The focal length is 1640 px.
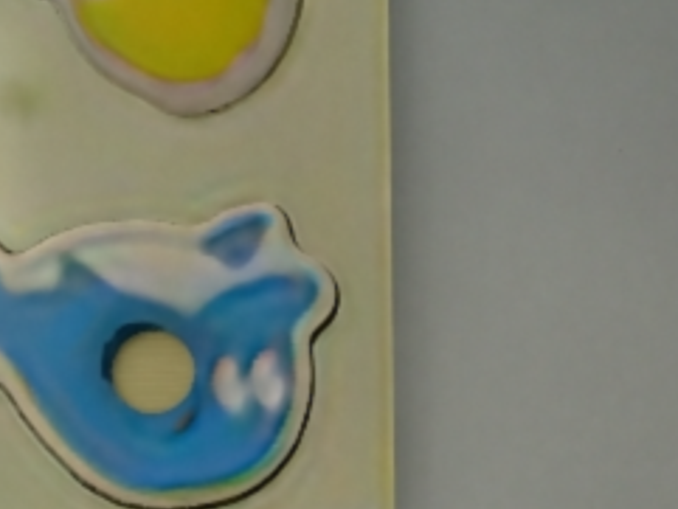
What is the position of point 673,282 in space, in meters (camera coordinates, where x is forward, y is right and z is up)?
(0.304, 0.060, -0.005)

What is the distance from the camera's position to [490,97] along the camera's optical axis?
0.288 meters

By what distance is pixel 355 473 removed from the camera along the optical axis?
0.281m

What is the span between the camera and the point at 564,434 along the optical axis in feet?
0.986

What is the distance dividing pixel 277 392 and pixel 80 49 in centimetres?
6.6

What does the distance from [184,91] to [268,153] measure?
1.7cm

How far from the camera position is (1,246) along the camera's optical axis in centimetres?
26.0

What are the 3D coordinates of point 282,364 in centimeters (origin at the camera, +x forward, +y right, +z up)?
(27.4, -0.9, -1.8)

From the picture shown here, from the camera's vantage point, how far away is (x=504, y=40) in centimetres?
28.8

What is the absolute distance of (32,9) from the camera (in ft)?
0.831

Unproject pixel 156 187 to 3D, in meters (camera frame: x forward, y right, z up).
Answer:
(0.264, -0.030, 0.011)

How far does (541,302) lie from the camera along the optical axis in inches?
11.65

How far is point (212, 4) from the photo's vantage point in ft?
0.875

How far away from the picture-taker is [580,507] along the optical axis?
0.303 metres
